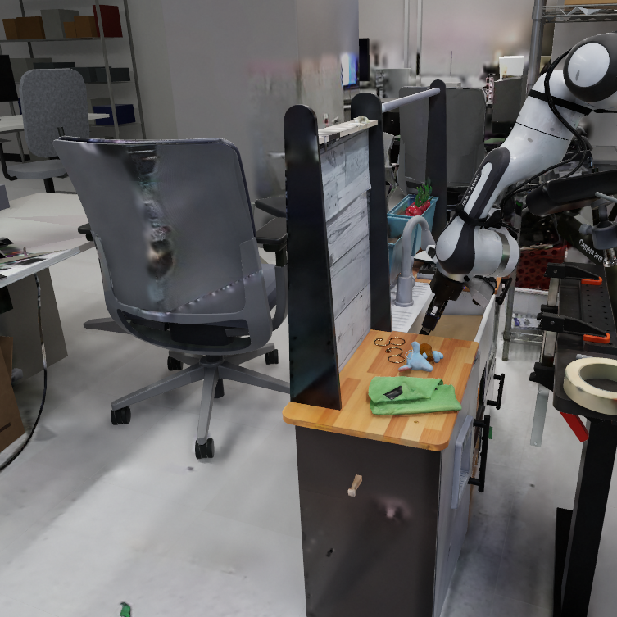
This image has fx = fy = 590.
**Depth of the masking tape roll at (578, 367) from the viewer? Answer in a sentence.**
The depth is 81.0 centimeters.

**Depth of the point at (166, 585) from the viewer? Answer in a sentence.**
The depth is 146.4 centimeters.

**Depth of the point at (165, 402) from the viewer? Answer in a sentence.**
The depth is 222.8 centimeters.

